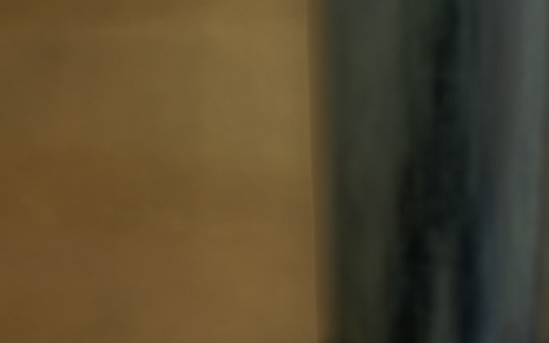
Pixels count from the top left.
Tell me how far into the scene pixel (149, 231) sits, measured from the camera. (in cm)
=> 15.3 cm
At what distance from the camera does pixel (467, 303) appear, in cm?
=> 9.5 cm
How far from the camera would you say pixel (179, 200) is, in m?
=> 0.151 m
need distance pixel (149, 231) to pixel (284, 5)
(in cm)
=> 3.2 cm
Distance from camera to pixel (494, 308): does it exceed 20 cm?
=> no
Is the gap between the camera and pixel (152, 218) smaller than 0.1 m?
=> no
